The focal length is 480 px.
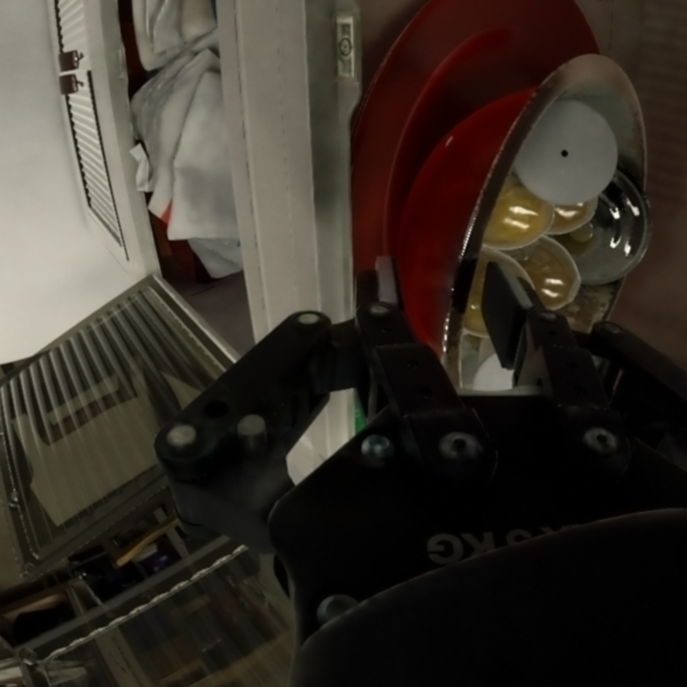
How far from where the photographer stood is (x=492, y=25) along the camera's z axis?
19.3 cm

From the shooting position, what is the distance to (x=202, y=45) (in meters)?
0.31

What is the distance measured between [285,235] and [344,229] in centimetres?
2.5

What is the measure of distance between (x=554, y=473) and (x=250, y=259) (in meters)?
0.17

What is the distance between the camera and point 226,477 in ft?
0.28

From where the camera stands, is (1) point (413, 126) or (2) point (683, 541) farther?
(1) point (413, 126)

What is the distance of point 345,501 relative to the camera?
0.07 metres

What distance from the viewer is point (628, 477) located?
77mm

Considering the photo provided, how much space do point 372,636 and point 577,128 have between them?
7.21 inches

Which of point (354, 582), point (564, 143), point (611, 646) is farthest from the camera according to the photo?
point (564, 143)

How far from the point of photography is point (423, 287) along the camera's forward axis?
191 millimetres

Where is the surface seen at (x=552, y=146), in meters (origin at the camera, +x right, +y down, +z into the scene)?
(0.084, -0.076, 0.165)

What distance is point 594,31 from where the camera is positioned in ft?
0.89

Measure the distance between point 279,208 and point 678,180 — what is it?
0.30 meters

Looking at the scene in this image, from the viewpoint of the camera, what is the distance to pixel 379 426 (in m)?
0.09

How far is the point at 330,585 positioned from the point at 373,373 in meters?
0.05

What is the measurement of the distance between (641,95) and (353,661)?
38.6cm

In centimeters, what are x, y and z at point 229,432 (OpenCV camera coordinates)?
(-2.1, 1.7, 8.5)

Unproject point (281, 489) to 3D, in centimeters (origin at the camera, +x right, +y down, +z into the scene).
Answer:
(-1.1, 2.6, 8.2)

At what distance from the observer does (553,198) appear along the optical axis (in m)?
0.18

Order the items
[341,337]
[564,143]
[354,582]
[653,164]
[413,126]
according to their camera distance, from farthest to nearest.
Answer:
[653,164], [413,126], [564,143], [341,337], [354,582]

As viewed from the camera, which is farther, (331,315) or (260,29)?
(331,315)

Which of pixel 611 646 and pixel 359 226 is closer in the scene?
pixel 611 646
